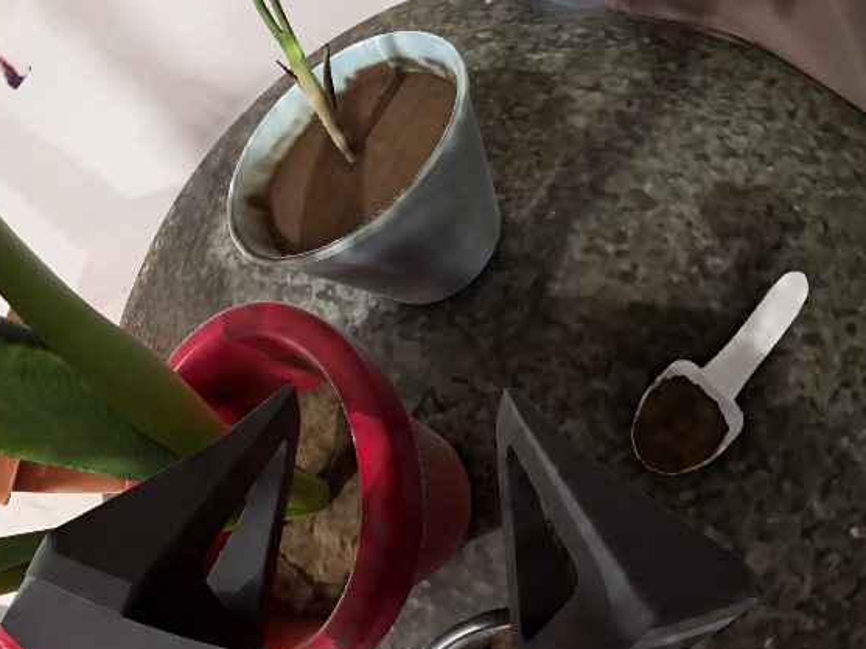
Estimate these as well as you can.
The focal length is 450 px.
end effector tip to the sprout near (307, 84) distance (inches) = 5.9
fingertip offset to the white scoop near (703, 419) (inches) = 5.1 to the right / 1.8 down / 1.2 forward
lateral and vertical TCP move to the spot at pixel (807, 433) (inches) = 7.2 to the right / 1.7 down
sideways alignment to the spot at pixel (392, 77) (inches) = 0.4 to the left
